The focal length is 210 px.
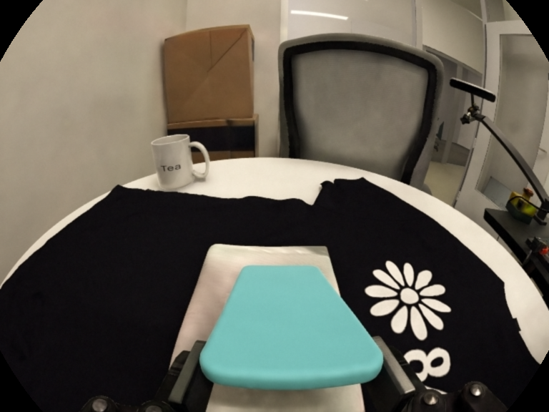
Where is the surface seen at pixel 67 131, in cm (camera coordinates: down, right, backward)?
(-24.9, -69.1, -44.1)

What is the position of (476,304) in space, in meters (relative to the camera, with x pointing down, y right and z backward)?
(0.118, 0.243, -0.155)

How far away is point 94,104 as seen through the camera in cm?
54.5

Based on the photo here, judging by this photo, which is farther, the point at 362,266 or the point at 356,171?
the point at 356,171

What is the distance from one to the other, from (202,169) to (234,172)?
0.273 ft

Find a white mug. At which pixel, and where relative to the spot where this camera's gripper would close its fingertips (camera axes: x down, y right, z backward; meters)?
[183, 173], offset (-0.132, -0.188, -0.308)

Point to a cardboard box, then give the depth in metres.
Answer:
(204, 90), 1.055 metres

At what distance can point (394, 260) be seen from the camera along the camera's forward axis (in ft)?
0.768

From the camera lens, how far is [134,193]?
0.374 m

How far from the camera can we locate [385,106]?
1.388 ft

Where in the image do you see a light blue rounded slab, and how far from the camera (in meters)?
[281,330], 0.083 meters

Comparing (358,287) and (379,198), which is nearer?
(358,287)

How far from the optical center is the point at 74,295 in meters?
0.158

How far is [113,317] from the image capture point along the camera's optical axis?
15.0cm

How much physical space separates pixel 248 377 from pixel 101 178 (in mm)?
927

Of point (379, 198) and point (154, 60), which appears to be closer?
point (379, 198)

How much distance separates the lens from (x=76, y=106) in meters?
0.456

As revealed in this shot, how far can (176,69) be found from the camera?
3.165 feet

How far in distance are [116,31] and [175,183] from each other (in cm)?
85.5

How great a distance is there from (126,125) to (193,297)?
982 millimetres
